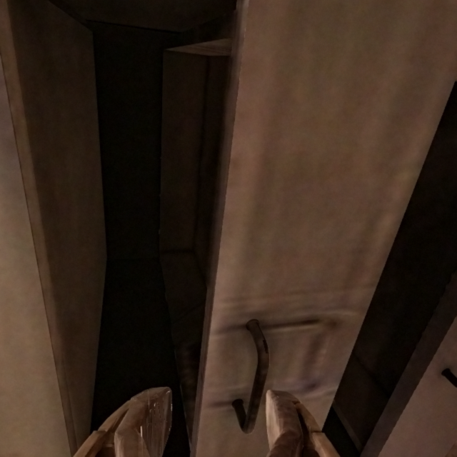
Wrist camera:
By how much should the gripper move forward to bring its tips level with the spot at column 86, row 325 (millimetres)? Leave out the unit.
284
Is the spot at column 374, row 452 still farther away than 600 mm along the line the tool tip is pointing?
No
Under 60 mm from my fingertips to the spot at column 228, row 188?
No
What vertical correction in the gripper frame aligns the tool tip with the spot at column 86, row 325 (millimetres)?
down by 64
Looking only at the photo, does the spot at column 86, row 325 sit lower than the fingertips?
No
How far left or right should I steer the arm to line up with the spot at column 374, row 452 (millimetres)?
right by 194
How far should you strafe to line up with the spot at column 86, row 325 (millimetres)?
left by 193
